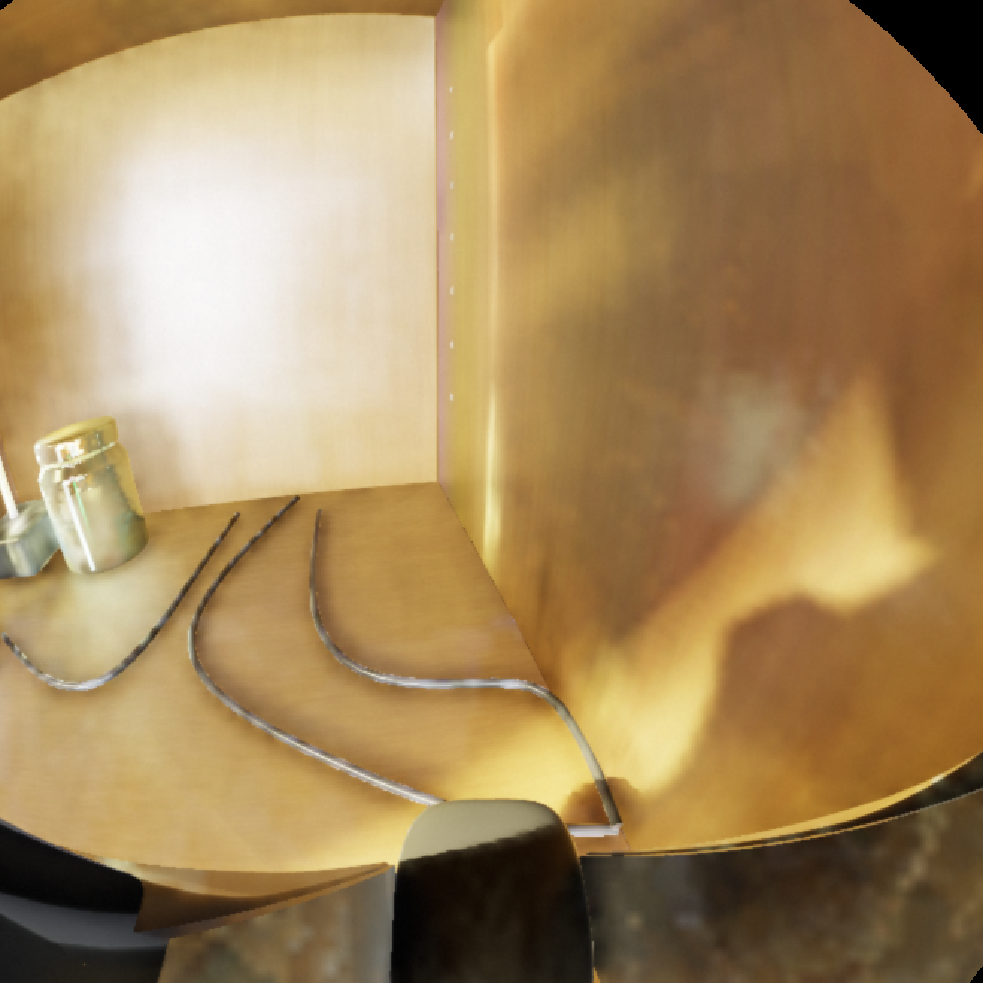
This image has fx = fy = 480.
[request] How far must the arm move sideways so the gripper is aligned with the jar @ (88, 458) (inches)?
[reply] left: 7.7 inches
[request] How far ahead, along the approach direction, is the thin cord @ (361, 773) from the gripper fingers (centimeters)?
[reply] about 6.2 centimeters
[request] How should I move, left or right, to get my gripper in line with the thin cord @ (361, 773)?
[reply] left
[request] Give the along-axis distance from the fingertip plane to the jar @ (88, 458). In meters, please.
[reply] about 0.153 meters
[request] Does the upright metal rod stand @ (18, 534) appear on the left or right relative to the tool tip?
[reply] left
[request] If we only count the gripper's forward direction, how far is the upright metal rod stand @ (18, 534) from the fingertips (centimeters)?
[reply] about 15.5 centimeters
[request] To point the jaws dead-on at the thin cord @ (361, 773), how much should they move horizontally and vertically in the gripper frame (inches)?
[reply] left: 1.2 inches / down: 0.7 inches
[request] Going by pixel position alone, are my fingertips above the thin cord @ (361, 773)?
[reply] no
